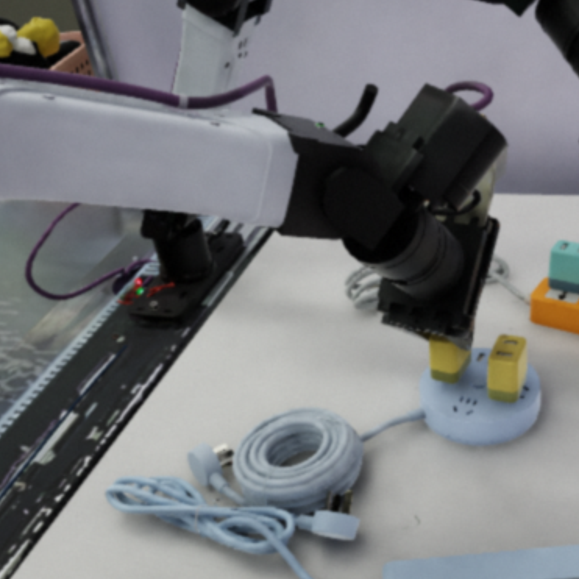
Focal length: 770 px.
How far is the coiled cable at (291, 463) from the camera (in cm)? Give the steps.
True span ≈ 12.9 cm
Edge pixels: (220, 491), (360, 436)
Span in the image = sqrt((360 - 220)^2 + (491 - 436)^2) = 150 px
Distance from the camera = focal length * true span / span in the image = 770 * 12.9 / 150 = 66.2 cm
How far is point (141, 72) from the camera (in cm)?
116.6
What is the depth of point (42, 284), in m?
1.006
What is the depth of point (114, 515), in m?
0.669
